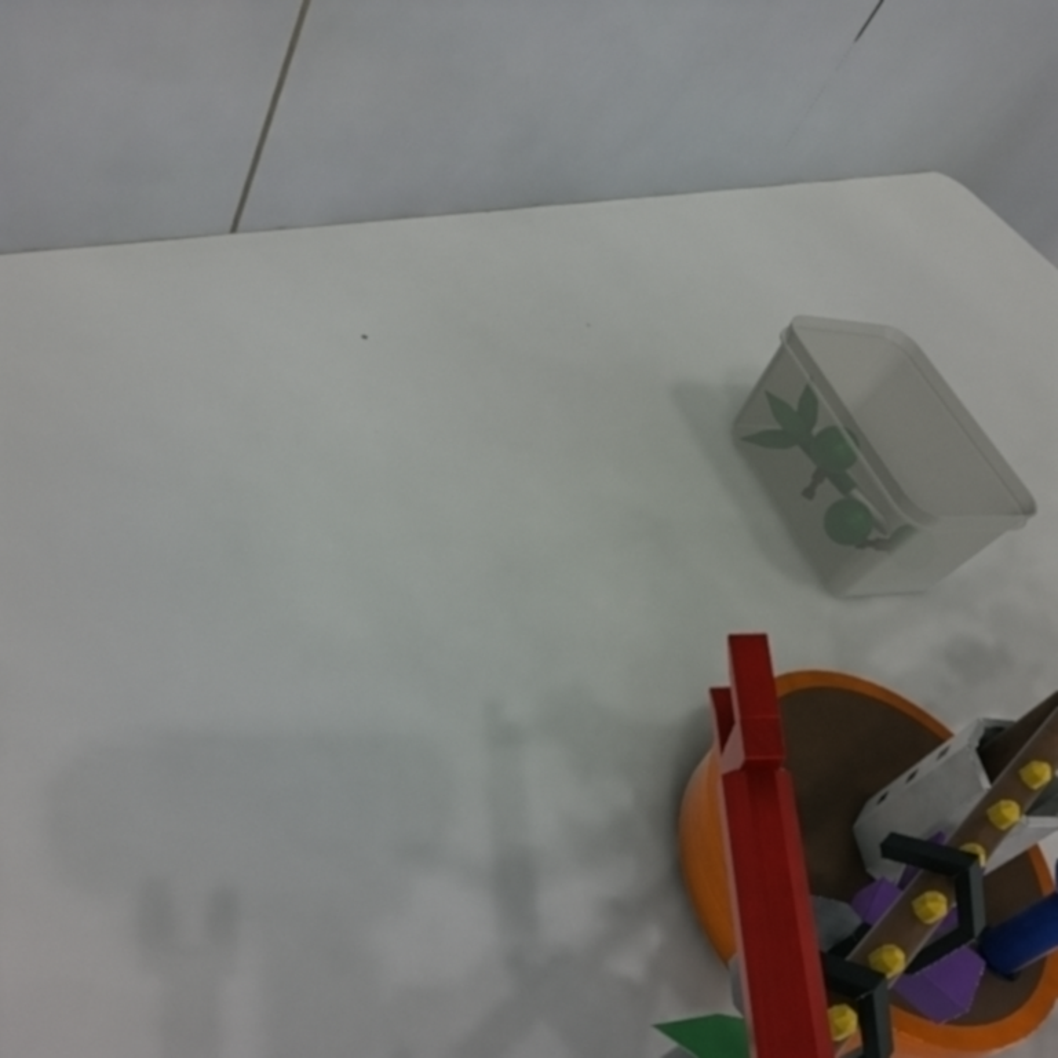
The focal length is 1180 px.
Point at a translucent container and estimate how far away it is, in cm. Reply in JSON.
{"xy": [874, 493], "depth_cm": 48.6}
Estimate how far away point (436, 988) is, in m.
0.322
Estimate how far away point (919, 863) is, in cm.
26.2
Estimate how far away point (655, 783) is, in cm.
40.3
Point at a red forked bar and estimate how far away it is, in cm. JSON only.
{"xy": [754, 824], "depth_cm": 19.5}
